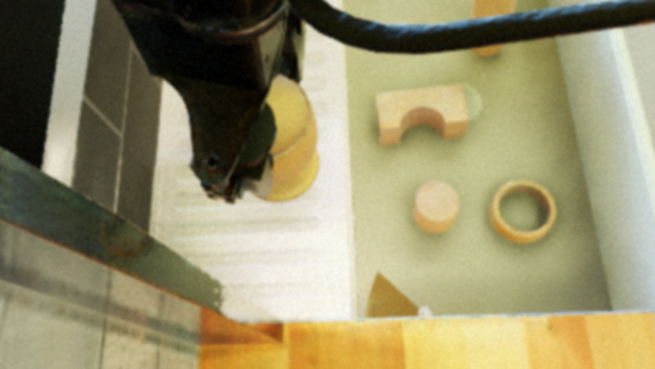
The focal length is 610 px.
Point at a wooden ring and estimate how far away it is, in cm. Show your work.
Pixel: (522, 186)
Opposite edges: (500, 189), (544, 233)
Size in pixels = √((544 - 500)² + (233 - 189)²) = 62 px
Real size ≈ 4.0 cm
Distance from the camera = focal length · real size / size in pixels = 610 · 4.0 / 62 = 39.4 cm
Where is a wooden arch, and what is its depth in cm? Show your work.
Pixel: (450, 122)
Opposite edges: (376, 119), (467, 110)
Size in pixels = √((467 - 376)² + (119 - 110)²) = 91 px
Real size ≈ 6.3 cm
Distance from the camera = focal length · real size / size in pixels = 610 · 6.3 / 91 = 42.2 cm
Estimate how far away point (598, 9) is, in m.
0.108
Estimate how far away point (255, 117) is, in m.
0.215
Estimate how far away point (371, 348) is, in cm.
31.7
